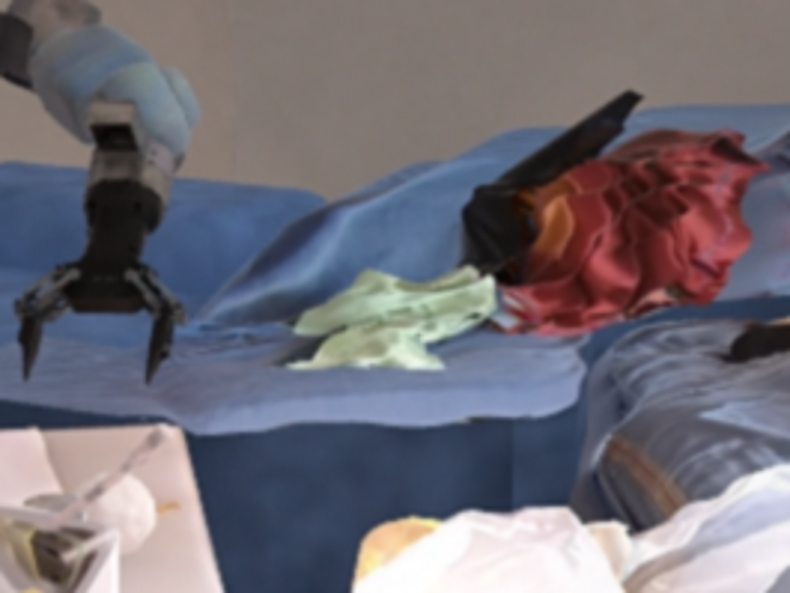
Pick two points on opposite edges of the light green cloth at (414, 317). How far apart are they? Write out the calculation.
Real size: about 25.9 cm
Opposite edges: (301, 317), (485, 317)
Size in the image = 485 - 301 = 184 px
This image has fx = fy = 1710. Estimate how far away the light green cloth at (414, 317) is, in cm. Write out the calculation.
Depth = focal length * real size / size in the image = 1710 * 25.9 / 184 = 240.7 cm
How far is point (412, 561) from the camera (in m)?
1.297
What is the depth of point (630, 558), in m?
1.515
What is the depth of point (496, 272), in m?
2.381
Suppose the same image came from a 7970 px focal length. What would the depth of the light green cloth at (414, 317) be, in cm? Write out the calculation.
Depth = focal length * real size / size in the image = 7970 * 25.9 / 184 = 1121.9 cm
